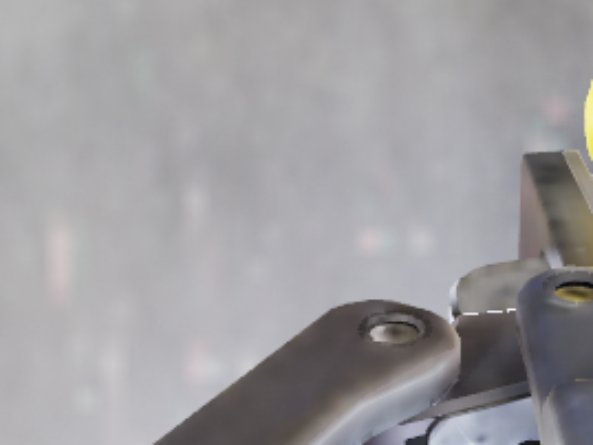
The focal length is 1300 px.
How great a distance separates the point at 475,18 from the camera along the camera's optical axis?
0.602 feet

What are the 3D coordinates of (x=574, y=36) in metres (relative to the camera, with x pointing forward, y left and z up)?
(0.184, -0.040, 0.027)

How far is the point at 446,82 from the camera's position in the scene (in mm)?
188

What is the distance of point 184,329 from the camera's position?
8.13 inches

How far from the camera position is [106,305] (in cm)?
20.6

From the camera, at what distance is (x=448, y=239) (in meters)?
0.20

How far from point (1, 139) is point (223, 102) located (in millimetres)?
33

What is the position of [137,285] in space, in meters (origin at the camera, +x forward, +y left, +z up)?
(0.204, 0.024, -0.010)

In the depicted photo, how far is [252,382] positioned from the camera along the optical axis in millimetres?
113

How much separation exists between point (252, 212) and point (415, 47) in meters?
0.04

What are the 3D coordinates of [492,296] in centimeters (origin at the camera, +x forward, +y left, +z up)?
(13.6, -2.1, -0.8)

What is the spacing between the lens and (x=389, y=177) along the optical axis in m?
0.19

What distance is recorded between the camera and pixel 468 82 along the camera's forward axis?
18.7 cm

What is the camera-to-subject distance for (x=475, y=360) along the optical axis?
0.409 ft
